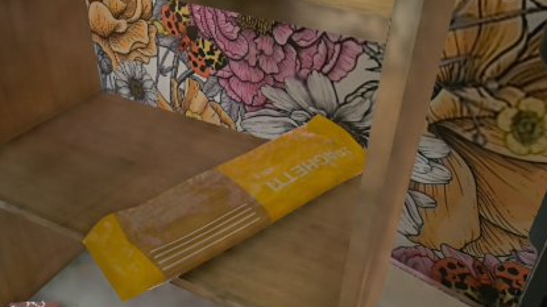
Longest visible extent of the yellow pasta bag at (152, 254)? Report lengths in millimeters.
266 millimetres end to end.
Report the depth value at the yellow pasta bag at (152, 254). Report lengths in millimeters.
It's 325 millimetres away.
